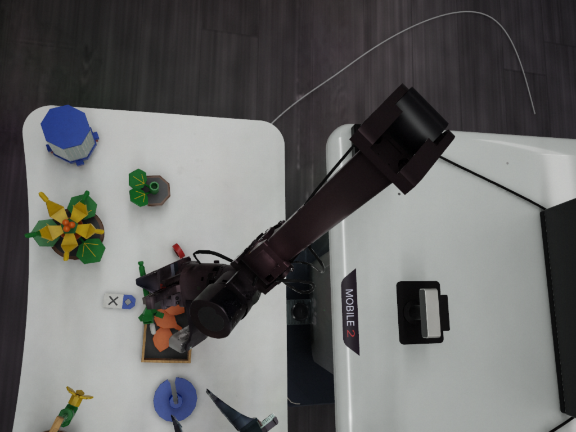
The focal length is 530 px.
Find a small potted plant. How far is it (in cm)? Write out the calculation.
Location: (145, 196)
Edges: (132, 187), (169, 187)
Span in the image = 169 - 132 = 37 px
True span ≈ 6.6 cm
Depth = focal length * true span / span in the image = 530 * 6.6 / 37 = 94.5 cm
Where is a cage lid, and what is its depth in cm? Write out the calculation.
Location: (164, 409)
Edges: (154, 404), (196, 394)
Span in the image = sqrt((196 - 154)^2 + (404 - 394)^2) = 43 px
True span ≈ 7.1 cm
Depth = focal length * true span / span in the image = 530 * 7.1 / 43 = 87.5 cm
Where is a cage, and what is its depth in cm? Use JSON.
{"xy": [65, 129], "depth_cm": 83.2}
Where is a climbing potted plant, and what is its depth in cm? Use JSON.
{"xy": [77, 398], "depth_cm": 70.1}
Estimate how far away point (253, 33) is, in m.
1.772
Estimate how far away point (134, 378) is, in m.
0.888
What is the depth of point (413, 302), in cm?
93.2
